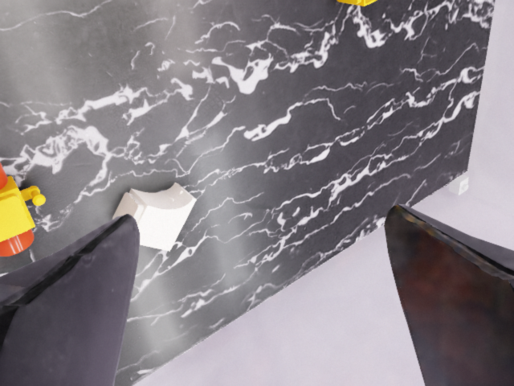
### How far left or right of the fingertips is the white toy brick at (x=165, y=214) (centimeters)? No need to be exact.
left 7 cm

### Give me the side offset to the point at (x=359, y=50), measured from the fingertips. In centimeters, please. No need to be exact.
right 11 cm

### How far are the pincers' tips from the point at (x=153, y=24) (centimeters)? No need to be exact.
about 23 cm

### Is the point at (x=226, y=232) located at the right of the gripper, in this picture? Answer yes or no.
no

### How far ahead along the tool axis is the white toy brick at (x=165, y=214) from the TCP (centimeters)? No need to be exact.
about 12 cm

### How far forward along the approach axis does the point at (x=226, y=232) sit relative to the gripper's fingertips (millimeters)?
about 160 mm

